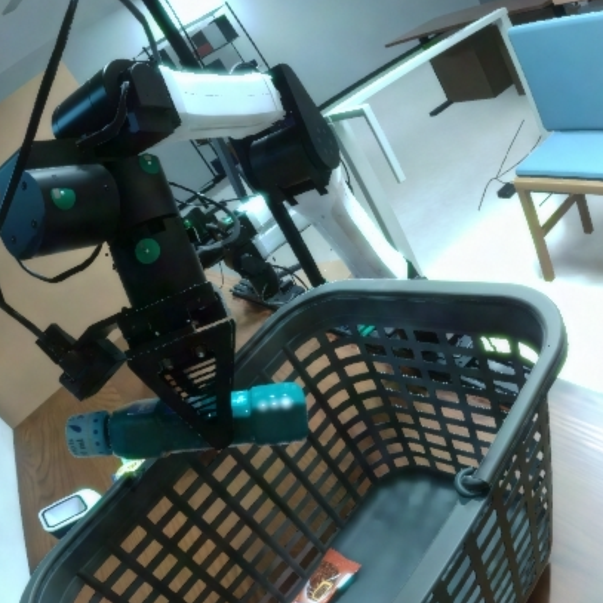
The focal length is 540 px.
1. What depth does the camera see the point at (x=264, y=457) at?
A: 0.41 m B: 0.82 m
B: 0.82 m
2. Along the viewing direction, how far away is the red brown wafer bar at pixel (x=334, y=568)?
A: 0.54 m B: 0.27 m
A: 0.54 m
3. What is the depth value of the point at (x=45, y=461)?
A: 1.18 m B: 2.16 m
A: 1.18 m
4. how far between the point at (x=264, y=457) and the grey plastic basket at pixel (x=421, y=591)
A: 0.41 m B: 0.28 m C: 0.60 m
C: 0.60 m
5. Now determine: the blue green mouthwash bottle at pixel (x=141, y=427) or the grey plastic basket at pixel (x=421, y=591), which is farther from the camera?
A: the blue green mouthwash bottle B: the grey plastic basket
A: the blue green mouthwash bottle
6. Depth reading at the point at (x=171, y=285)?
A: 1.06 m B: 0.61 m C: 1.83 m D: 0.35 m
D: 0.35 m
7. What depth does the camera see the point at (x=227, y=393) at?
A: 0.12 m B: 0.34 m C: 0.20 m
B: 0.34 m
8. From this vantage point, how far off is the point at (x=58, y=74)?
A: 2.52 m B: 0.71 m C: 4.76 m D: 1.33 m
D: 1.33 m
